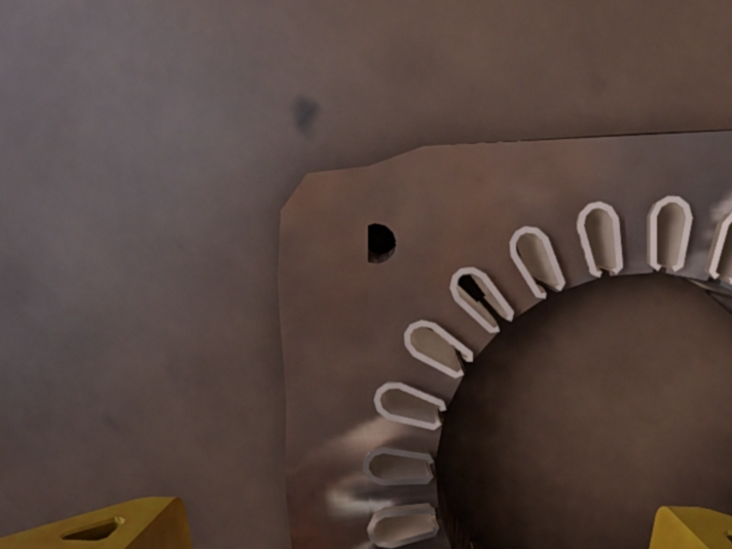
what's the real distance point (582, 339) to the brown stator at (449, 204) Roughly 4.8 cm.
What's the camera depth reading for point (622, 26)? Roughly 13.5 cm.
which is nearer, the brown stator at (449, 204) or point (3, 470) The brown stator at (449, 204).
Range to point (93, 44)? Roughly 14.0 cm.
